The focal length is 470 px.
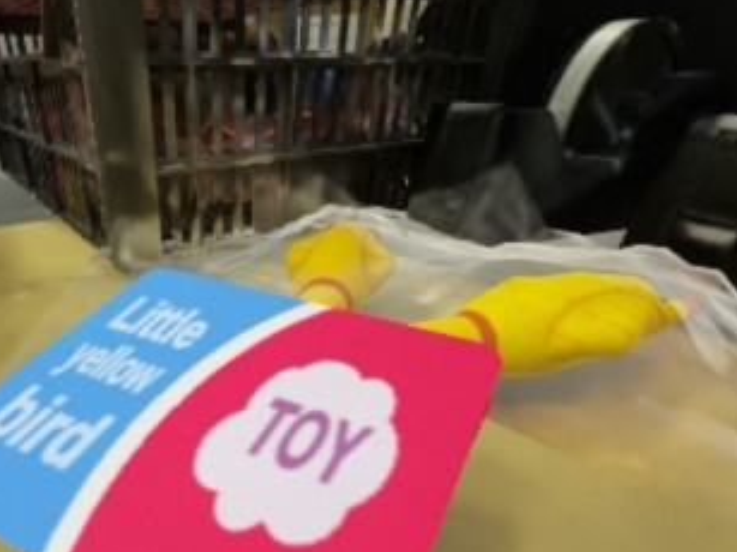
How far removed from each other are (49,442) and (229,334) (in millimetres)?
38

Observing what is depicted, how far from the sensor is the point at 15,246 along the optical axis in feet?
0.77

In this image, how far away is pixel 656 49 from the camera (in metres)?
0.35

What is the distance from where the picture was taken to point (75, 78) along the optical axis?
225 millimetres

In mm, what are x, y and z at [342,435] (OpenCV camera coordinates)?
(-5, 24, 69)

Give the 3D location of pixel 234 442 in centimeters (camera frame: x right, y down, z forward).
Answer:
(-2.0, 2.5, 6.4)

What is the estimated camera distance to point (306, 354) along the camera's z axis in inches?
3.27

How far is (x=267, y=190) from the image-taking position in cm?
27.6

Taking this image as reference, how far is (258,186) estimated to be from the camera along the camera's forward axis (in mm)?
270

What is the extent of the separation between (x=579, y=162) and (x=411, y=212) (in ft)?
0.28

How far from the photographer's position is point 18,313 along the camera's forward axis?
164mm

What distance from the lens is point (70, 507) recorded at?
5.0cm

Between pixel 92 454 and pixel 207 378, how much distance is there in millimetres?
24

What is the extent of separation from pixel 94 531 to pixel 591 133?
1.142ft

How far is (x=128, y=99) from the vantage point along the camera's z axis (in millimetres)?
196

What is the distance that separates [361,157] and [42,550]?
0.30 metres

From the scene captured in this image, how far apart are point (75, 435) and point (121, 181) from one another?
17.1 centimetres

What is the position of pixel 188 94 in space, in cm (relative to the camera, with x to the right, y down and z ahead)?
(-8.8, -8.3, 22.2)
